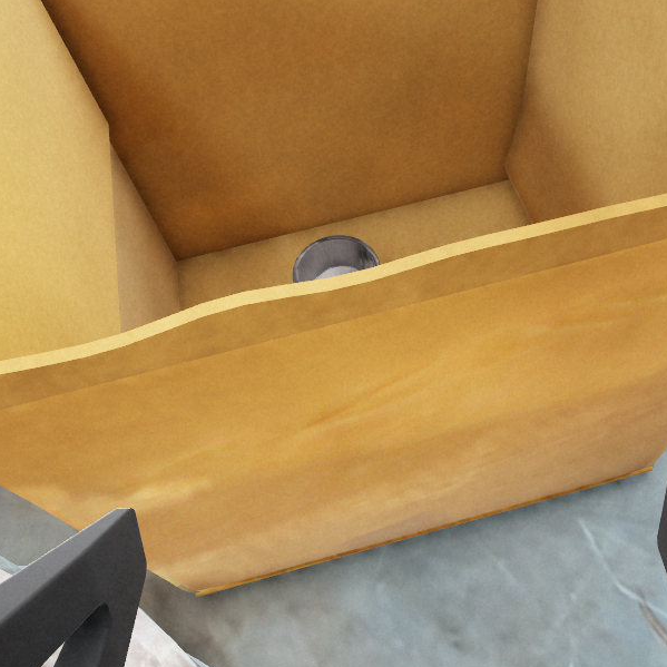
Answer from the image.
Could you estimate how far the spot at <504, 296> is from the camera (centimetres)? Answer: Estimated at 15.2 centimetres.
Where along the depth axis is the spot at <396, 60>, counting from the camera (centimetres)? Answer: The camera is 35.7 centimetres from the spot at <396, 60>.
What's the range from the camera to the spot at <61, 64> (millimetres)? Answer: It's roughly 294 millimetres from the lens.
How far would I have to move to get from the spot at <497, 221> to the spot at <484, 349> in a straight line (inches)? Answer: Approximately 11.8 inches.
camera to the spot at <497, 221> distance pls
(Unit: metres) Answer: 0.450 metres.
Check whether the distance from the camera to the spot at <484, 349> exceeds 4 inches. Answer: yes
